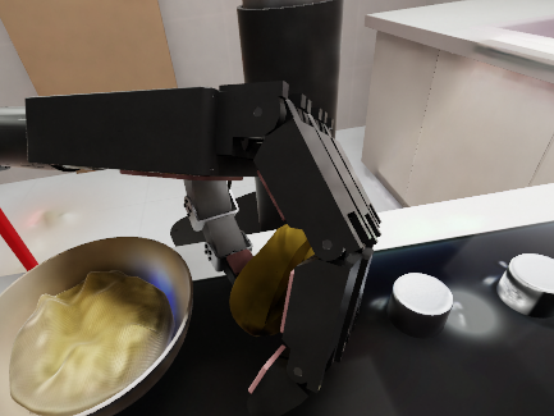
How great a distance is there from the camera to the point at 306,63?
1.700 feet

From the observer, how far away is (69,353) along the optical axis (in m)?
0.200

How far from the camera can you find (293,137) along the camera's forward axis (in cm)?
13.2

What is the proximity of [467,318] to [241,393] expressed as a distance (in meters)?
0.178

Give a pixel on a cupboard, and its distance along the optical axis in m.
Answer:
(393, 63), 1.487 m

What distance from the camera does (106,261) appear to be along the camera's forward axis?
0.272 m

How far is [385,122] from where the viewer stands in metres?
1.624

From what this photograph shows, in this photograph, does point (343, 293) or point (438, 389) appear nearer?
point (343, 293)

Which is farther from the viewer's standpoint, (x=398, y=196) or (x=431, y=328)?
(x=398, y=196)

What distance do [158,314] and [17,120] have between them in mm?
179

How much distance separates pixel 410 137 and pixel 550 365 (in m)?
1.332

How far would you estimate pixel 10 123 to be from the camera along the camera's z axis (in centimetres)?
23.3

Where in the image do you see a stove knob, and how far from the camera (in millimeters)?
[536,279], 251 millimeters

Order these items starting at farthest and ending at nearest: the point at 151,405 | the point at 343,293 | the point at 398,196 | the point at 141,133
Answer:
1. the point at 398,196
2. the point at 151,405
3. the point at 141,133
4. the point at 343,293

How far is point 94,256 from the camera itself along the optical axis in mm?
268

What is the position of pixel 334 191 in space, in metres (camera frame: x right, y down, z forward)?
(0.022, -0.006, 0.133)

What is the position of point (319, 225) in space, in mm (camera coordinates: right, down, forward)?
(15, 8, 130)

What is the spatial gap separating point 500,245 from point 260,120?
28.9cm

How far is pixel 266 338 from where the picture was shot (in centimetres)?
24.8
